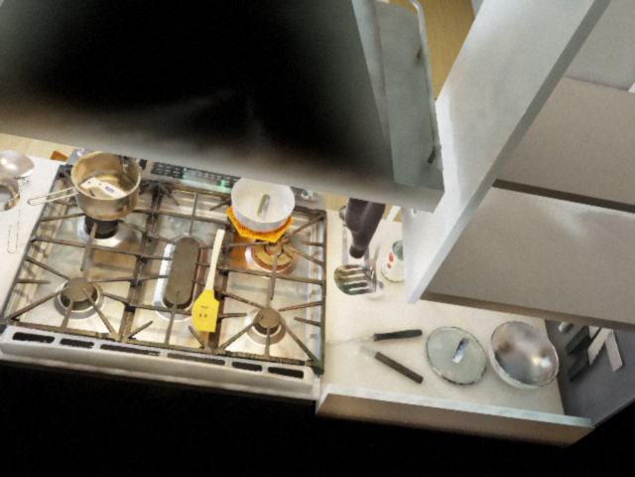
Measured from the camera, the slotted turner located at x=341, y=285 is 4.3 feet away.
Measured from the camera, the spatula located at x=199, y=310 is 5.2 feet away.
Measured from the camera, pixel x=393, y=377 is 5.4 feet away.
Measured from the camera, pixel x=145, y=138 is 2.9 feet away.
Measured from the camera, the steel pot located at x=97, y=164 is 5.7 feet away.
